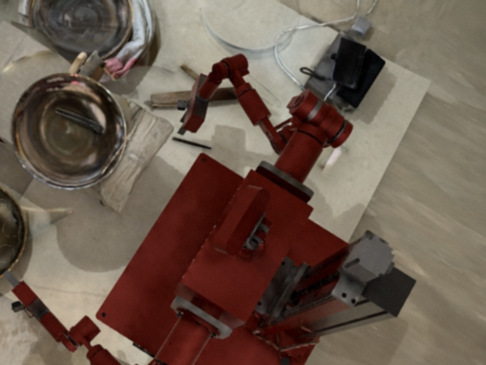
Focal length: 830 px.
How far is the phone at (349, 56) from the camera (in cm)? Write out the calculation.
Physical size ≈ 14.9 cm
Opposite edges: (342, 85), (353, 41)
Size in pixels = sqrt((353 - 342)^2 + (85 - 41)^2) = 45 px
Depth = focal length * physical size / size in pixels = 830 * 14.9 / 45 = 274.8 cm
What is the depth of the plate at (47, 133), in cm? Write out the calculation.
Physical size ≈ 32.3 cm
Opposite edges: (67, 73), (67, 189)
Size in pixels = 189 - 73 = 116 px
Depth = focal length * physical size / size in pixels = 830 * 32.3 / 116 = 231.1 cm
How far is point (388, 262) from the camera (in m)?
1.416
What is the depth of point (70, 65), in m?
2.415
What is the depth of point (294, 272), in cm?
205.5
